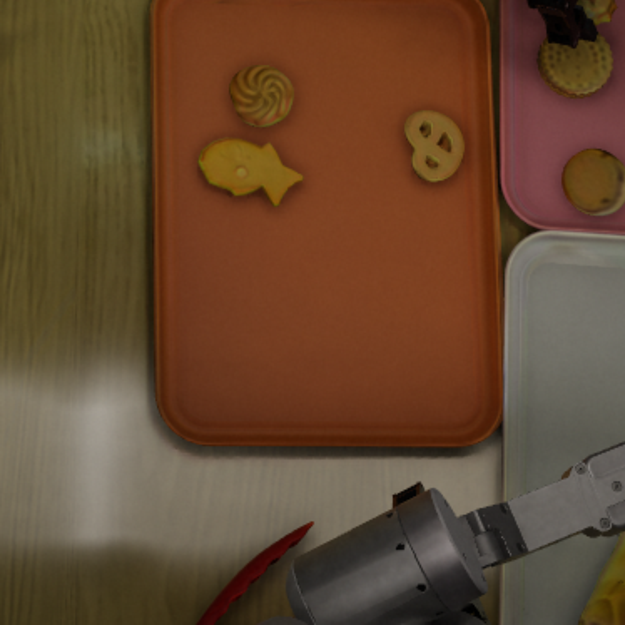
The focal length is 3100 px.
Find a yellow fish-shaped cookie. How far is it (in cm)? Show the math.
Location: (251, 167)
Opposite edges: (199, 155), (300, 182)
Apparent size = sqrt((300 - 199)**2 + (182 - 155)**2) = 105 px
Real size ~ 6.5 cm
Distance from the camera = focal length * real size / apparent size = 3100 * 6.5 / 105 = 191.9 cm
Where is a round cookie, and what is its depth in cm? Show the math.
Location: (602, 174)
Opposite edges: (595, 149), (595, 215)
Apparent size = 215 - 149 = 66 px
Real size ~ 4.3 cm
Distance from the camera = focal length * real size / apparent size = 3100 * 4.3 / 66 = 202.0 cm
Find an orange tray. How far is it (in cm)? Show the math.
Location: (356, 279)
Opposite edges: (152, 210), (499, 205)
Apparent size = sqrt((499 - 152)**2 + (210 - 205)**2) = 347 px
Real size ~ 21.7 cm
Distance from the camera = focal length * real size / apparent size = 3100 * 21.7 / 347 = 193.9 cm
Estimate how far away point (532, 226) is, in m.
1.936
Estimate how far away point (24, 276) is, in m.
1.869
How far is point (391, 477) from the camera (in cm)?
189.2
